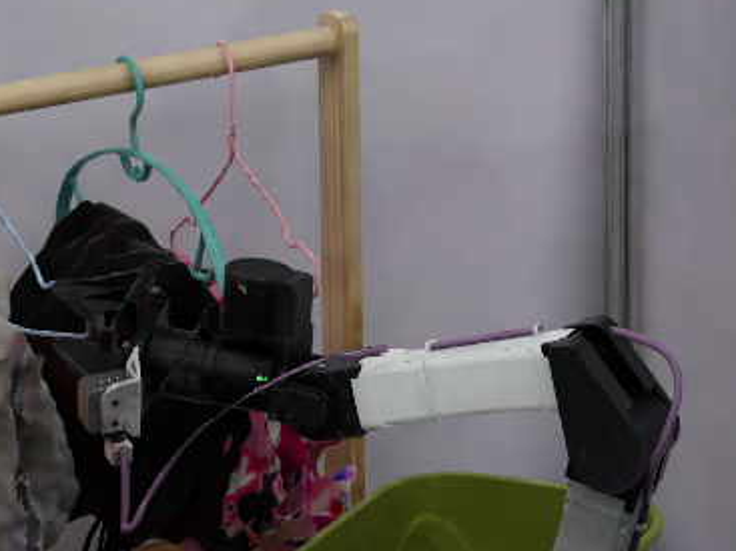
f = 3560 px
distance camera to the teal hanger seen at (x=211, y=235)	10.2 ft
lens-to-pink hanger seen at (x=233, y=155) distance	10.8 ft
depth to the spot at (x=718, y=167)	11.1 ft
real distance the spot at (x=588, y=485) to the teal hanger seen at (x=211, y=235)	1.6 ft
